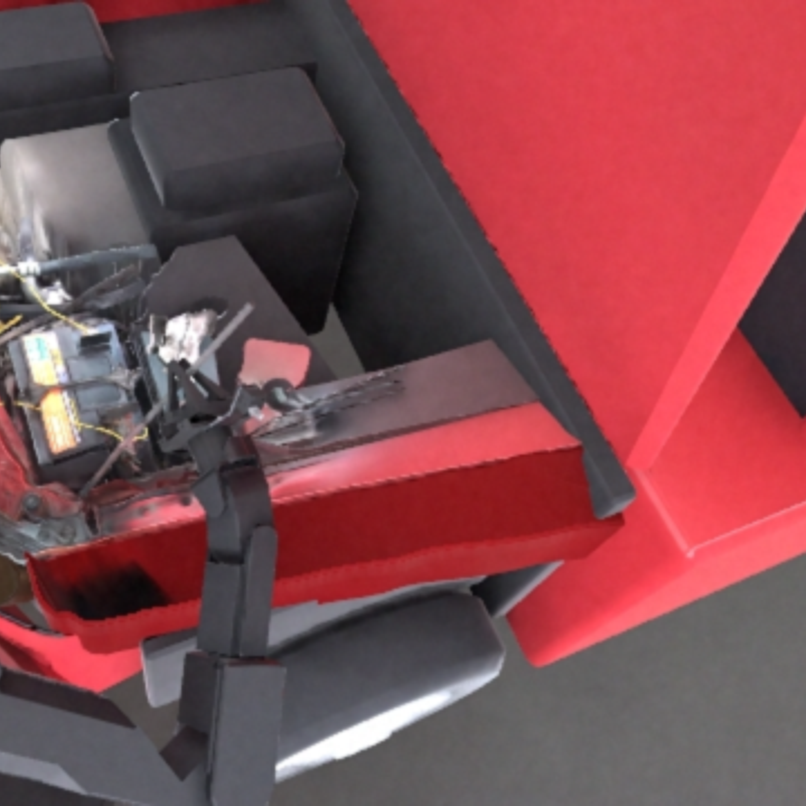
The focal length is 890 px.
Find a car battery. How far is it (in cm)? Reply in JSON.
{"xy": [52, 439], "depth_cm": 137.3}
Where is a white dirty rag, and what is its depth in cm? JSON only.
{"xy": [182, 341], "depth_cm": 143.2}
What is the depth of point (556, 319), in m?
1.36
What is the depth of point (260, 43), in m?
1.95
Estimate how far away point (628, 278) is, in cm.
103.8
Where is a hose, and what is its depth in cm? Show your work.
Position in the image: (54, 269)
Opposite edges: (38, 269), (156, 248)
Span in pixels = √((156 − 38)² + (269 − 248)²) = 120 px
Physical span ≈ 21.1 cm
Depth = focal length × physical span ÷ span in pixels = 890 × 21.1 ÷ 120 = 156.5 cm
